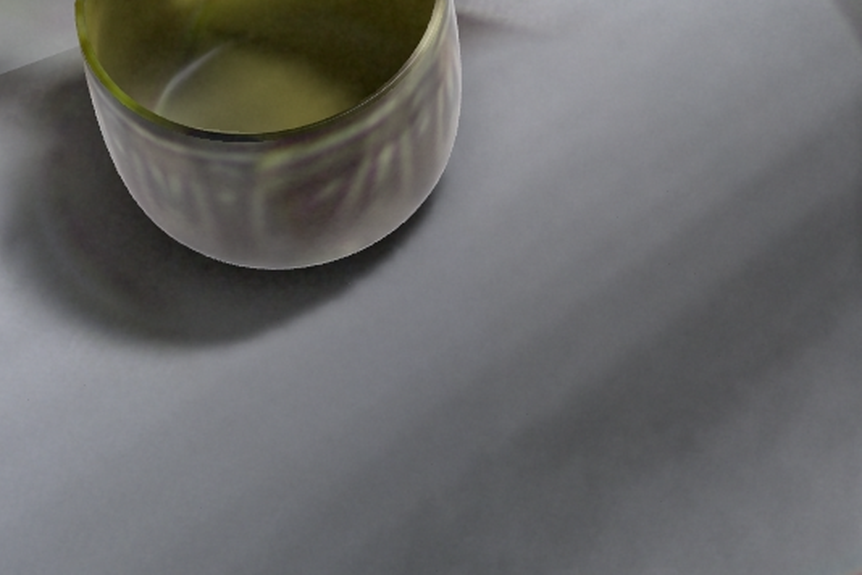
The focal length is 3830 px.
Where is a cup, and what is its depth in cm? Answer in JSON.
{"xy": [326, 92], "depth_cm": 56.8}
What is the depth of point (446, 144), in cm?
54.7
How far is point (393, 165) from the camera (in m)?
0.535
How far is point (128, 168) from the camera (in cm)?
54.2
